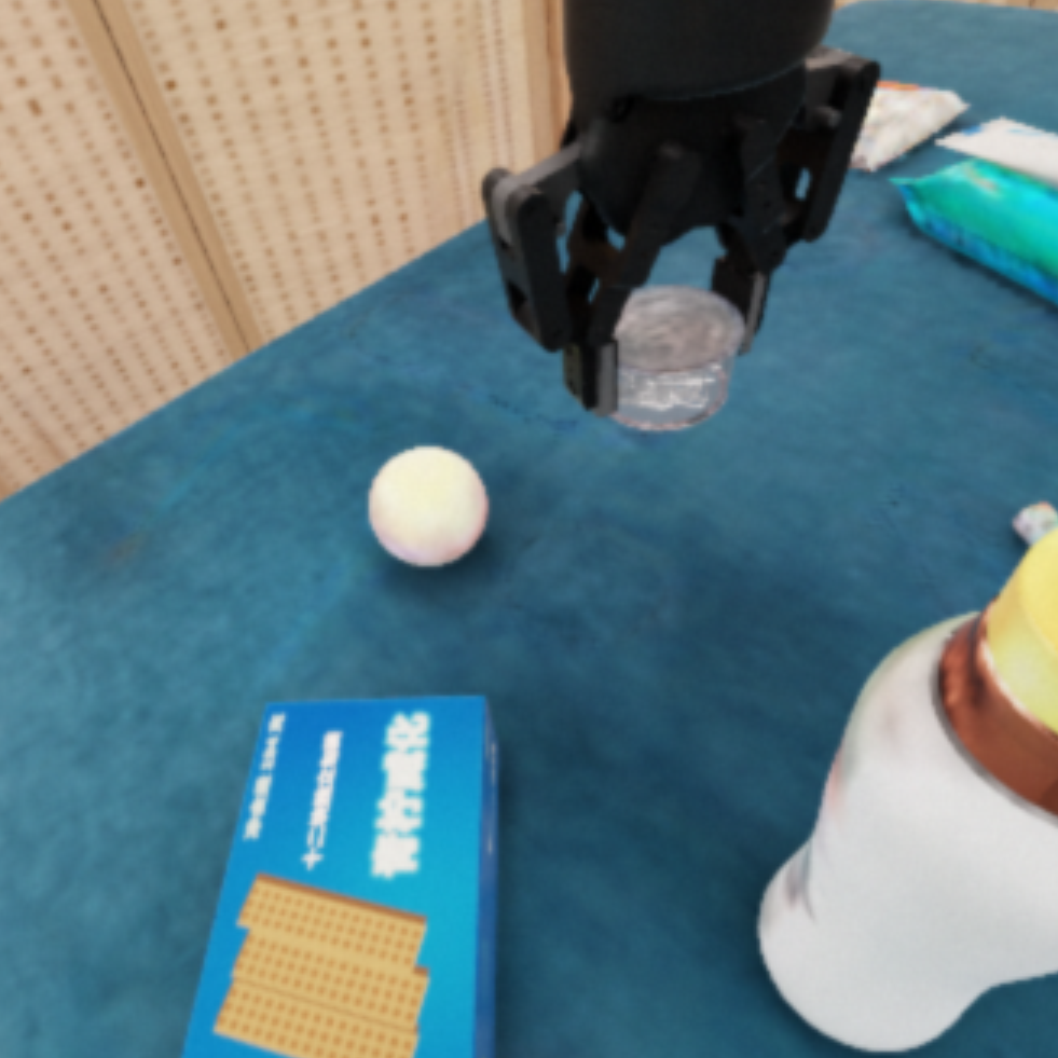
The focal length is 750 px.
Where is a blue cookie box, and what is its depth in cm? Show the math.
Location: (338, 836)
Edge pixels: (204, 970), (494, 975)
Apparent size = sqrt((494 - 204)^2 + (975 - 970)^2) = 290 px
Actual size ≈ 10.0 cm
Depth = focal length * actual size / apparent size = 750 * 10.0 / 290 = 25.9 cm
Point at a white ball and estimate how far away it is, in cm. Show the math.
Location: (412, 509)
Edge pixels: (385, 549), (469, 466)
Apparent size = sqrt((469 - 385)^2 + (549 - 466)^2) = 118 px
Actual size ≈ 6.1 cm
Depth = focal length * actual size / apparent size = 750 * 6.1 / 118 = 38.8 cm
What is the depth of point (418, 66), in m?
1.04
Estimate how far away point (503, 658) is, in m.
0.37
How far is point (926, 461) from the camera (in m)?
0.40
